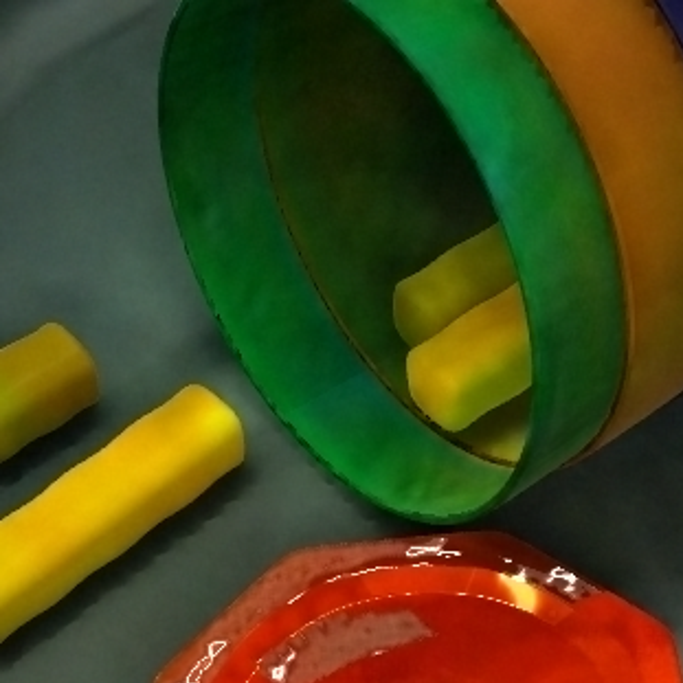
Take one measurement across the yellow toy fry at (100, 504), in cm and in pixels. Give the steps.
Real span ~ 1.3 cm
Opposite edges: (73, 467), (131, 546)
Span in pixels = sqrt((131 - 73)**2 + (546 - 467)**2) = 98 px
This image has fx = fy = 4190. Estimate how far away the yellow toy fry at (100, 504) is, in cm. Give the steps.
Distance from the camera = focal length * real span / span in pixels = 4190 * 1.3 / 98 = 55.6 cm
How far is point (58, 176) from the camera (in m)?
0.59
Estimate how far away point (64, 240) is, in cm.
58.6
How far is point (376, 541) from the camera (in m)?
0.53
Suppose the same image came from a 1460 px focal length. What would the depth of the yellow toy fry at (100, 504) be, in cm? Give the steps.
Distance from the camera = focal length * real span / span in pixels = 1460 * 1.3 / 98 = 19.4 cm
